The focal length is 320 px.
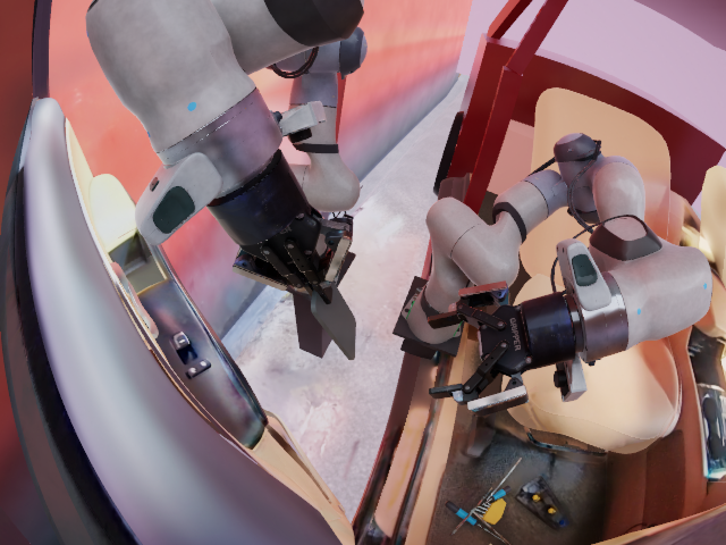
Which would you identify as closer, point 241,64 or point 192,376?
point 241,64

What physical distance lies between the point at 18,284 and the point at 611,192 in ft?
2.464

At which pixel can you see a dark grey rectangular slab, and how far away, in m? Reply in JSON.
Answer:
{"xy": [335, 323], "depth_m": 0.365}

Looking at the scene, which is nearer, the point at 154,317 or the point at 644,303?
the point at 644,303

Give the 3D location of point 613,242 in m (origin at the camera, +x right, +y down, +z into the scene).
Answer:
(0.279, -0.034, 0.282)

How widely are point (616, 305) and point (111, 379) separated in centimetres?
39.0

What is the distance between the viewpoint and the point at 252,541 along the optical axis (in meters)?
0.103

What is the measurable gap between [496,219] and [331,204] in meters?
0.376

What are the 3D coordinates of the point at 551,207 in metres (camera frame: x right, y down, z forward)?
(0.429, -0.148, 0.635)

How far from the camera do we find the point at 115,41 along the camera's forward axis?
0.110 metres

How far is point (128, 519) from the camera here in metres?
0.084

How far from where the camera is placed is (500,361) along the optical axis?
0.300m

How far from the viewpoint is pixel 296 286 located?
1.059 ft

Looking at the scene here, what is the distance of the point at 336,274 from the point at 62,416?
0.252m

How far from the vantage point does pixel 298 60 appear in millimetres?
507

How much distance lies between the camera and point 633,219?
0.289 metres

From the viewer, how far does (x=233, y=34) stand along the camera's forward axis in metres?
0.179

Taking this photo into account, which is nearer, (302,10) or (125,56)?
(125,56)

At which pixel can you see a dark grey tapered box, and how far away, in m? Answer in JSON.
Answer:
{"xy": [539, 504], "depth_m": 0.621}
